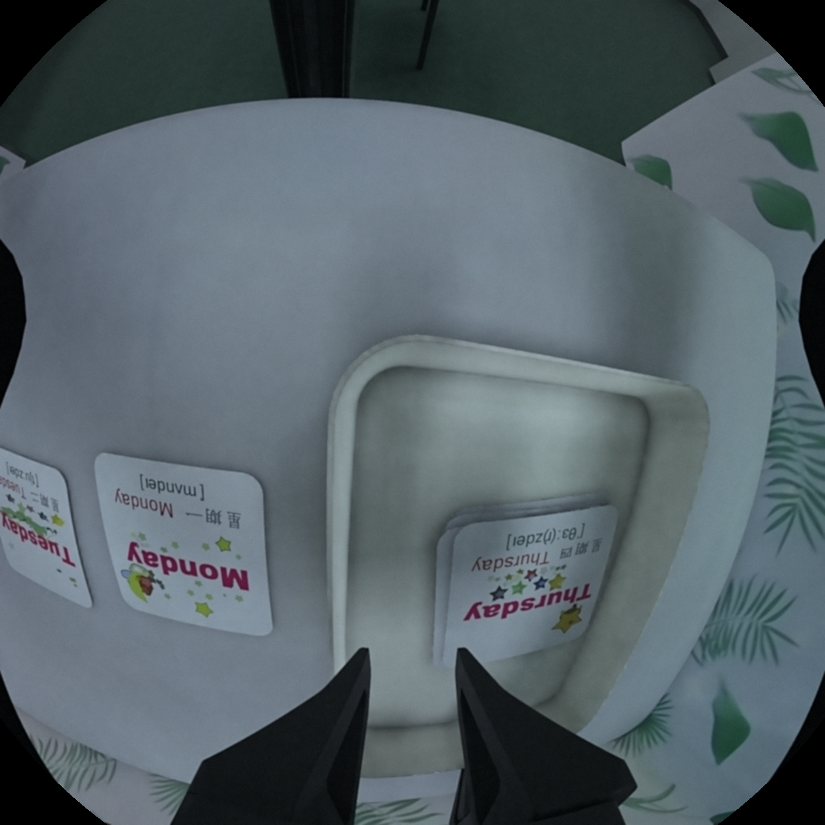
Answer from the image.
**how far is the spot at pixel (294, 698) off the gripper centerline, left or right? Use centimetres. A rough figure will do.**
It's 8 cm left.

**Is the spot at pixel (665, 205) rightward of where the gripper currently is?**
Yes

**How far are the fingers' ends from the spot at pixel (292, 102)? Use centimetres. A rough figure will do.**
Distance is 25 cm.

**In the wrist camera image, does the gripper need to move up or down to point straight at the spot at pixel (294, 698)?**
Down in the wrist-cam view.

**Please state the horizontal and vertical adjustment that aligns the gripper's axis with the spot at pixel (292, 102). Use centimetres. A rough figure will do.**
Shift 6 cm left and 24 cm up.

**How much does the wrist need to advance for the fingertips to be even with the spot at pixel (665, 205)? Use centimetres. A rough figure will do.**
The spot at pixel (665, 205) is 8 cm ahead.

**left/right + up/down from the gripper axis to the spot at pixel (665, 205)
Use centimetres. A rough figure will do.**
Go 17 cm right and 21 cm up.

